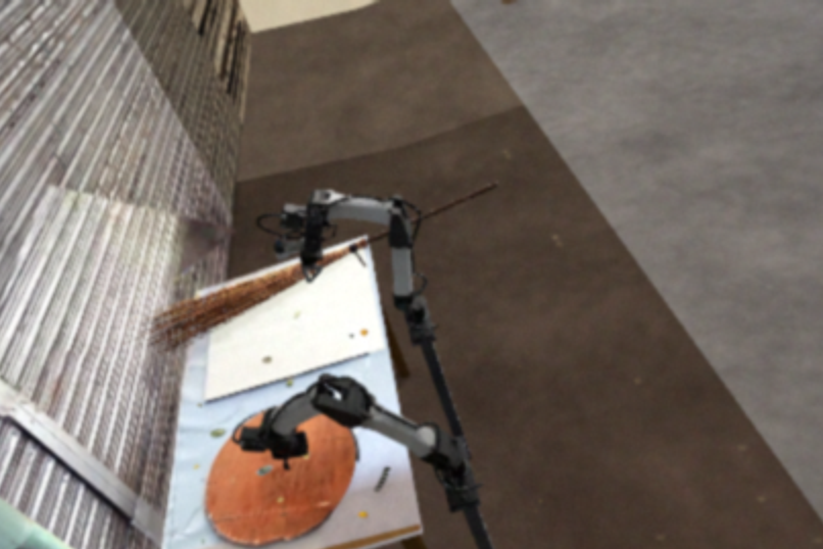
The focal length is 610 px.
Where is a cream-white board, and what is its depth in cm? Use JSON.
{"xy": [309, 343], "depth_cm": 214.5}
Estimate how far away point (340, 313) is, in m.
2.21
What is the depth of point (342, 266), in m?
2.40
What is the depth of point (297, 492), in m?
1.73
